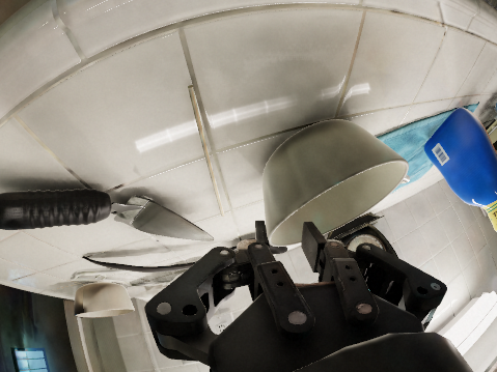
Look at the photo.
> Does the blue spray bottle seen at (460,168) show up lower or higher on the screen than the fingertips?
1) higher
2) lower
1
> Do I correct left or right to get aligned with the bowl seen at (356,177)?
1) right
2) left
1
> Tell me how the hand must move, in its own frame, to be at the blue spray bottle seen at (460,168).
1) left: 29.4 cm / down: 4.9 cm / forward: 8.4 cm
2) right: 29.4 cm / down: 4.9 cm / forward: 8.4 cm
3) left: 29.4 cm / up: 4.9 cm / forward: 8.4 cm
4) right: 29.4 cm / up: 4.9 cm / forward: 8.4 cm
4
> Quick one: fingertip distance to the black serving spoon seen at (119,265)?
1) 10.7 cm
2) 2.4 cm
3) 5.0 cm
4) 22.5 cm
4
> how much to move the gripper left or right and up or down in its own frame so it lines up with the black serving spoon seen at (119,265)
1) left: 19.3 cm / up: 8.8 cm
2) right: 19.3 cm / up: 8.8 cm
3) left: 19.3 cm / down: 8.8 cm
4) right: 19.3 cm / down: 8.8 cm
3
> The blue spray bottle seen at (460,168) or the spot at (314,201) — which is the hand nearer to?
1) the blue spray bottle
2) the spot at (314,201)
2
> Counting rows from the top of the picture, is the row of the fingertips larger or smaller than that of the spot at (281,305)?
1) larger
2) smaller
2
